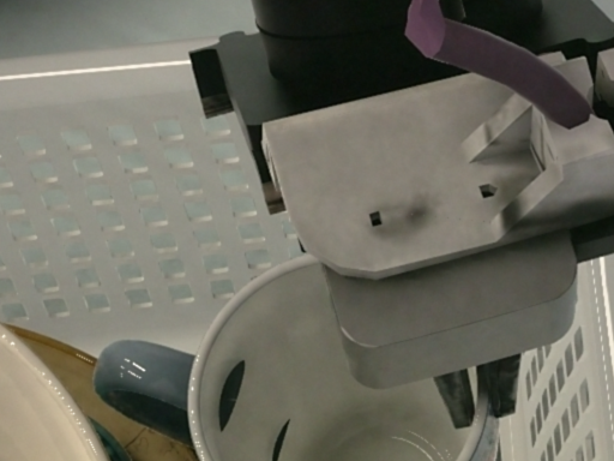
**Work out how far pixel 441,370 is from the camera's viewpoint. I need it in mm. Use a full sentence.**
From where the picture was taken, pixel 441,370 is about 518 mm away.

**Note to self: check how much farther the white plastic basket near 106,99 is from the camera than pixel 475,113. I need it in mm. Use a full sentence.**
The front-to-back separation from pixel 475,113 back to the white plastic basket near 106,99 is 175 mm.

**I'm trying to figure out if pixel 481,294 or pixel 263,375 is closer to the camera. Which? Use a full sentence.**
Checking pixel 481,294 against pixel 263,375, the one with less depth is pixel 481,294.

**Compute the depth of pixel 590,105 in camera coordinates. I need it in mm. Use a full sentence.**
The depth of pixel 590,105 is 495 mm.

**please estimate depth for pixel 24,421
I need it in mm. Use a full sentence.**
Pixel 24,421 appears at a camera distance of 691 mm.

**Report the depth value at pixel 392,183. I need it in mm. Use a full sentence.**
The depth at pixel 392,183 is 507 mm.

